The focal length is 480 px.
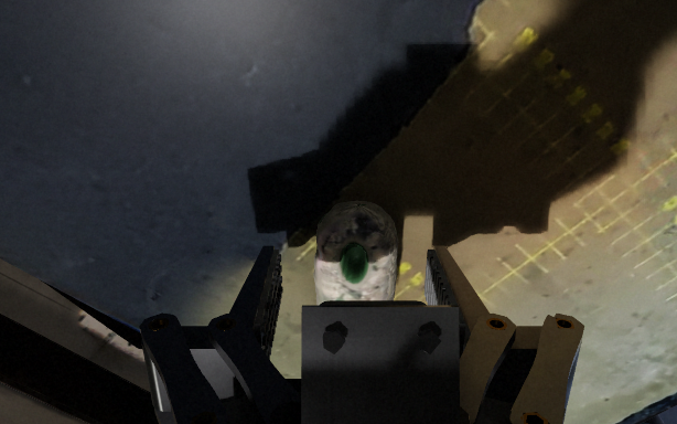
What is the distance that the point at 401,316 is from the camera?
8.3 centimetres

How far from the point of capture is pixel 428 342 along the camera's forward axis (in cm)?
8.1

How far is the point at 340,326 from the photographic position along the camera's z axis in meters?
0.083

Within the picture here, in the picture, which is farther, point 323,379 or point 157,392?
point 157,392

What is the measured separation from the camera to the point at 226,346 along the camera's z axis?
13.5 cm

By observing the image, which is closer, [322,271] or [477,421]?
[477,421]

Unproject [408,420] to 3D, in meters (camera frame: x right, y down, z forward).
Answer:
(0.012, 0.035, 0.083)

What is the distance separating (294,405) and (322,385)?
0.031 meters

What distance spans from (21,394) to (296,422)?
21.0cm

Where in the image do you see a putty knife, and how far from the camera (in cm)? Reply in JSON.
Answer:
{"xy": [339, 275], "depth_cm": 21.3}

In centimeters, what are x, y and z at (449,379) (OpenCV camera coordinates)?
(1.9, 2.9, 8.3)

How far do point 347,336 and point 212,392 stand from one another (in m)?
0.053

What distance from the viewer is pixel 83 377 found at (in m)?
0.273

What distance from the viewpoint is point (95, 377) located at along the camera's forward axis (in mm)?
278

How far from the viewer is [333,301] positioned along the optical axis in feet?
0.325

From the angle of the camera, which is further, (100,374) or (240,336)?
(100,374)

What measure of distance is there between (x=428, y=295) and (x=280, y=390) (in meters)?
0.097

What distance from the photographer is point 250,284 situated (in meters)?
0.174
